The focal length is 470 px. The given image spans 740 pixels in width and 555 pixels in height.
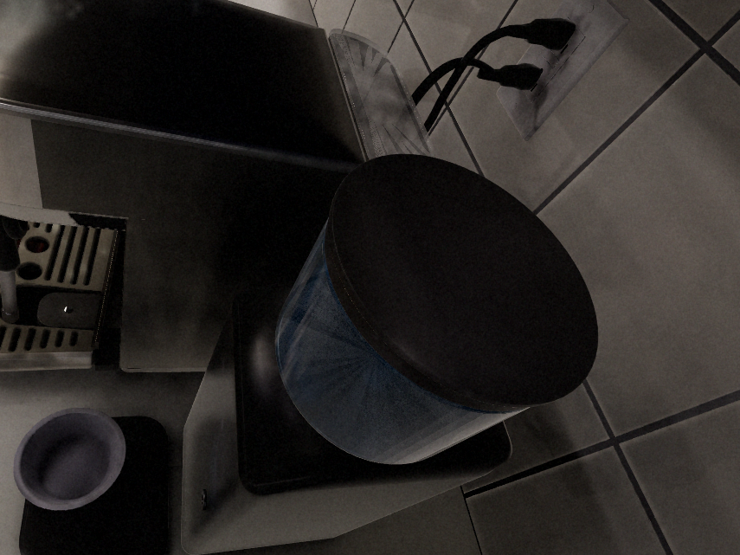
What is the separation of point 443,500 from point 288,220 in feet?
1.204

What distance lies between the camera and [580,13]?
42.1cm

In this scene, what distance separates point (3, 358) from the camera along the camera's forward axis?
35.8 centimetres

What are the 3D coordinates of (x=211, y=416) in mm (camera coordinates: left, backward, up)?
(104, -298, -91)

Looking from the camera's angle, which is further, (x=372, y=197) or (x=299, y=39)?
(x=299, y=39)

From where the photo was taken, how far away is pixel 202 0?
31.0 cm

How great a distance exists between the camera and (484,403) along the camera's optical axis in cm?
15.9

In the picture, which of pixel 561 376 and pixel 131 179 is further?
pixel 131 179

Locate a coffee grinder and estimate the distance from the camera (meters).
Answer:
(337,420), 0.196 meters

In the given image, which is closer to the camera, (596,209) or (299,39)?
(299,39)

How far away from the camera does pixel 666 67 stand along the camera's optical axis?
0.362 meters

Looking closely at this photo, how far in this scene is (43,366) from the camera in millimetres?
380

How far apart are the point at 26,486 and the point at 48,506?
2.2 centimetres

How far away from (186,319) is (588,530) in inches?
14.28

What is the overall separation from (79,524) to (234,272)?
0.233 metres

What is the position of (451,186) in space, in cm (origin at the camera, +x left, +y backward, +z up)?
(-3.5, -21.2, 4.0)

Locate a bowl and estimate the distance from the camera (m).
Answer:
(86, 468), 0.366 m

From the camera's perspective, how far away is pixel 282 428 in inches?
8.93

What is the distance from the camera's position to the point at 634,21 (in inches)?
15.14
